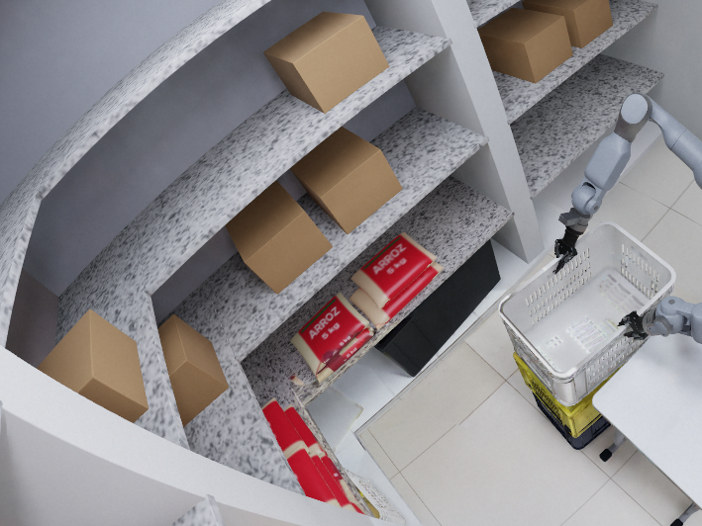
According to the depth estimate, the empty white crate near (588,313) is 1.61 m from the camera.
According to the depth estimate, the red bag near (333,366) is 2.20 m from the camera.
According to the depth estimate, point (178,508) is 0.87 m from the camera.
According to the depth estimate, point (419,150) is 2.13 m from the camera.
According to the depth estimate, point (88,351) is 1.10 m from the camera.
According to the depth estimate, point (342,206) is 1.91 m from the camera.
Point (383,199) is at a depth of 1.99 m.
